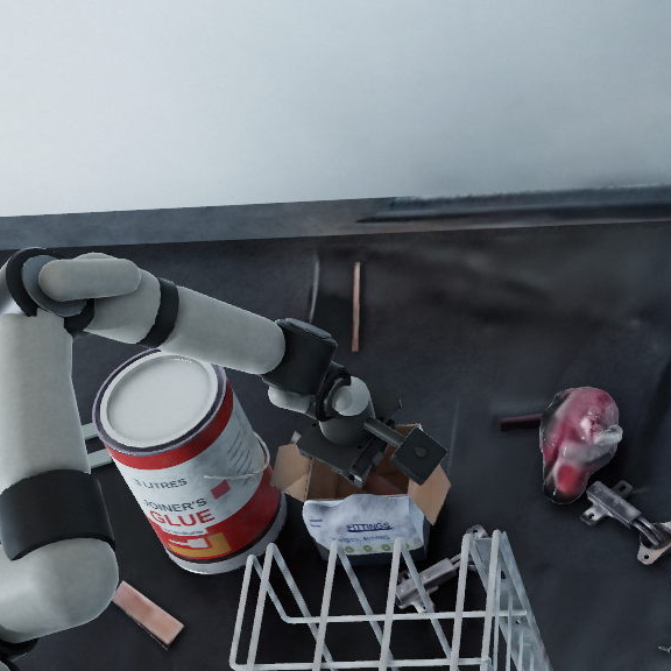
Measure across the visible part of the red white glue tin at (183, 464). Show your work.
True size ≈ 14.0 cm
Opposite edges: (134, 494), (250, 425)
Apparent size = √((250 - 134)² + (494 - 425)²) = 135 px
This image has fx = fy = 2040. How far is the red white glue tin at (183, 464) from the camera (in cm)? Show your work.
Depth = focal length × true size / apparent size = 2040 × 14.0 / 135 = 211.6 cm
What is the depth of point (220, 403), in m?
2.056
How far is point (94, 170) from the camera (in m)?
2.527
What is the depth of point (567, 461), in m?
2.113
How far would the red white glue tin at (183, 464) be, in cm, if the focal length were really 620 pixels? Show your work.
Depth = focal length × true size / apparent size = 620 × 14.0 / 135 = 64.3 cm
